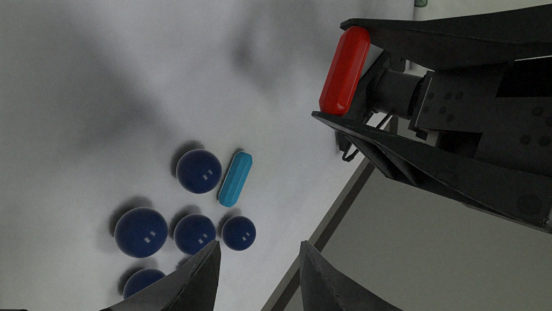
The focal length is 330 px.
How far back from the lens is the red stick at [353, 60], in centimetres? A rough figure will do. Around 18cm.
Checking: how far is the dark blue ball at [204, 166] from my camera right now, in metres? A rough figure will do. Roughly 0.23m.
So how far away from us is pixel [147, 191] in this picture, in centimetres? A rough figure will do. Its depth is about 24cm.
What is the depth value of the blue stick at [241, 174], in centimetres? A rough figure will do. 29cm from the camera.
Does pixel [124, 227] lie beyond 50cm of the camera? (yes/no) no
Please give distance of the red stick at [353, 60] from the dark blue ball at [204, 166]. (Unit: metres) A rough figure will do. Roughly 0.12m.
